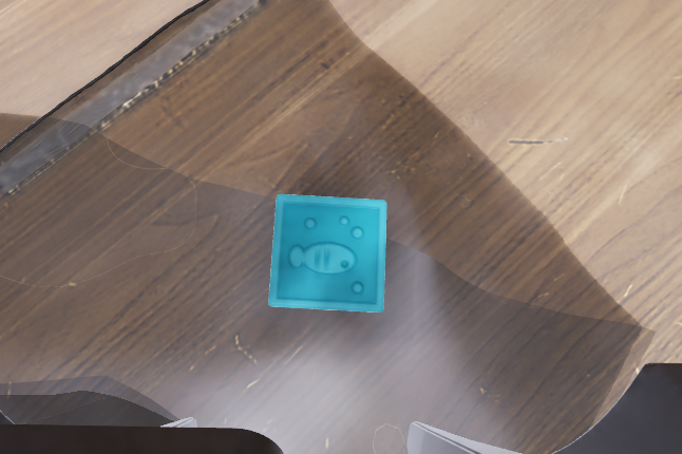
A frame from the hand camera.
Going by the hand-eye camera, the hand must shift toward point <151, 18> up.
Going by the hand-eye camera, the hand must shift toward the teal block up.
Going by the hand-eye camera, the hand must shift toward point <358, 210> up.
Going by the hand-eye camera, the hand must shift toward point <413, 35> up.
